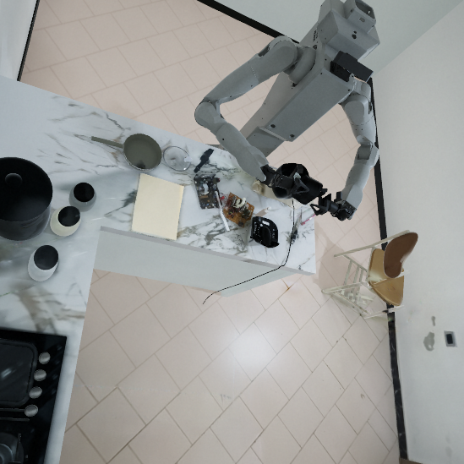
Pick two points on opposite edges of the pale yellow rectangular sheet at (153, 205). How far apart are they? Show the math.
Real size ~ 22.6 cm
Edge pixels: (135, 202), (179, 210)
Size in pixels = sqrt((179 - 135)**2 + (210 - 202)**2) = 45 px
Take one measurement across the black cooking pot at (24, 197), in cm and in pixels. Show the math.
Real size ~ 32.3 cm
Edge pixels: (13, 157), (13, 239)
Size in pixels = 239 - 157 = 82 px
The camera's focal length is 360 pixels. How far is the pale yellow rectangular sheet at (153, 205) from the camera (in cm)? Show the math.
Distance from the camera = focal length * real size / size in pixels = 360 * 22.6 / 45 = 180.8 cm
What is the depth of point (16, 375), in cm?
133.2
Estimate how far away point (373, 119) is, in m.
1.833
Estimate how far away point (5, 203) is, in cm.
123.6
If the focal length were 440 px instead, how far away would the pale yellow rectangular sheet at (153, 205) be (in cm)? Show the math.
Distance from the camera = focal length * real size / size in pixels = 440 * 22.6 / 45 = 221.0 cm
